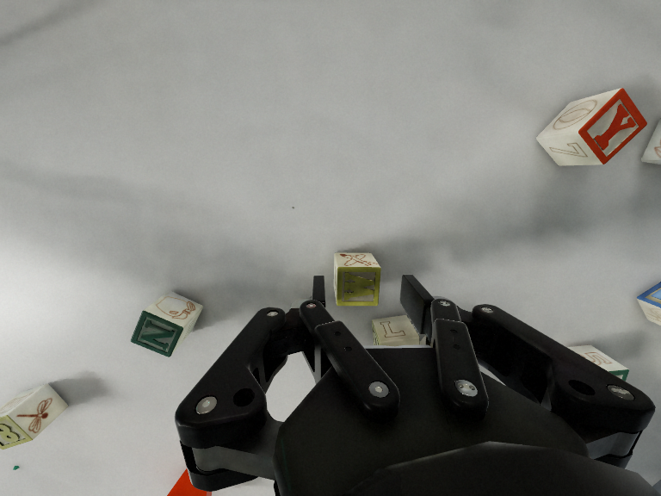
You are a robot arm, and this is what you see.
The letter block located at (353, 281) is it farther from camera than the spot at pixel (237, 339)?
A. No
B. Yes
B. Yes
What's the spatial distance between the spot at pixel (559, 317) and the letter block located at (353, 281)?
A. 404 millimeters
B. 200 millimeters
B. 200 millimeters
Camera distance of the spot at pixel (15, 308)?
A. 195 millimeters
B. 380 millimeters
A. 195 millimeters
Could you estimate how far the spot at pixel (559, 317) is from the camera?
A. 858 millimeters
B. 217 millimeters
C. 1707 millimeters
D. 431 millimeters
B. 217 millimeters
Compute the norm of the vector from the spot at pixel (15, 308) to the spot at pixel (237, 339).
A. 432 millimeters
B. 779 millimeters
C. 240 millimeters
C. 240 millimeters
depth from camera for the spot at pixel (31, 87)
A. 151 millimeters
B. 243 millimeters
A. 151 millimeters
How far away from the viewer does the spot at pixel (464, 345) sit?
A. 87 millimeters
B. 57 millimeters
A. 87 millimeters
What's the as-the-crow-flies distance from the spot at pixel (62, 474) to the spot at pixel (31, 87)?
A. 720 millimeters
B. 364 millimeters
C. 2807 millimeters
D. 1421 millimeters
B. 364 millimeters
